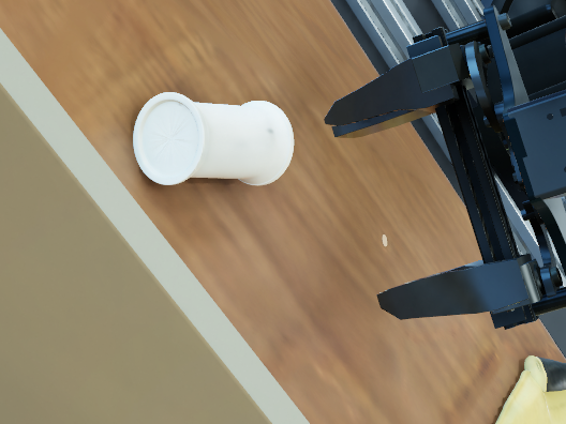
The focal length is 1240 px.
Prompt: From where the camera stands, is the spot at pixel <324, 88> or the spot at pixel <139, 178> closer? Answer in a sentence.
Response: Between the spot at pixel <324, 88> and the spot at pixel <139, 178>, the one that comes first in depth is the spot at pixel <139, 178>.

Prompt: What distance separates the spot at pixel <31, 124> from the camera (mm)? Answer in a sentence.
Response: The spot at pixel <31, 124> sits 146 millimetres from the camera.

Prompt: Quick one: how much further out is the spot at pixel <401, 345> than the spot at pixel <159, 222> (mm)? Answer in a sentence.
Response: The spot at pixel <401, 345> is more remote from the camera than the spot at pixel <159, 222> by 94 millimetres.

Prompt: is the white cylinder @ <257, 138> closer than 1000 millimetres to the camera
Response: Yes.

